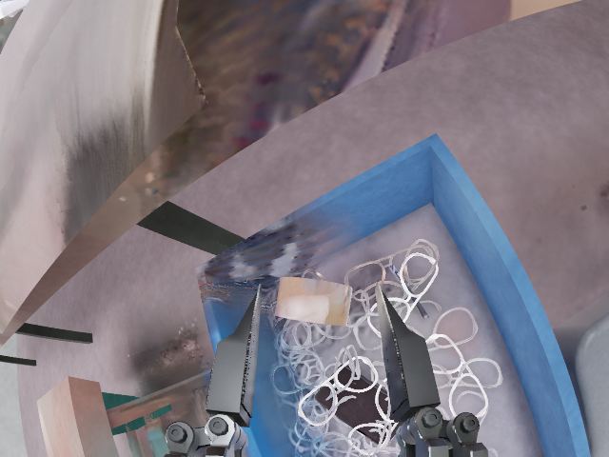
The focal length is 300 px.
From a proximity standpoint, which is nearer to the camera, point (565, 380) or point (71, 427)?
point (565, 380)

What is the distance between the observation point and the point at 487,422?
31.0cm

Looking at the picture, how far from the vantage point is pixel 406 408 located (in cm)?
8.1

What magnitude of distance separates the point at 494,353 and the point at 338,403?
0.797 ft

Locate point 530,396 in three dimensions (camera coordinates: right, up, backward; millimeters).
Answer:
(344, -256, -311)

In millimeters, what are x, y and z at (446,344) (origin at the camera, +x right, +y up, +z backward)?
(205, -166, -374)

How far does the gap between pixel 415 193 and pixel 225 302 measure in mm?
355

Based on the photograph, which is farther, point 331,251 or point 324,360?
point 331,251

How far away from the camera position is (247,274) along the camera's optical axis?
520mm

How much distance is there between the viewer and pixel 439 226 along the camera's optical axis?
47.1cm

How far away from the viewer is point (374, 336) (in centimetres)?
42.0

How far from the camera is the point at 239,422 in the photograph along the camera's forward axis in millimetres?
85

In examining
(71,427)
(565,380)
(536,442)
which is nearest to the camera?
(565,380)

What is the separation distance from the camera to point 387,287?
0.445 m

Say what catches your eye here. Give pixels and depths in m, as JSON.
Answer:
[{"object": "black phone", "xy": [358, 408], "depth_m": 0.372}, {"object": "tape roll", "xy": [292, 289], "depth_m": 0.375}]

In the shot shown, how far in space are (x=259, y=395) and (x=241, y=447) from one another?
376 mm

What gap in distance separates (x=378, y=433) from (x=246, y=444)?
36.3 centimetres

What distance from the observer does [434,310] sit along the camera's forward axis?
0.401m
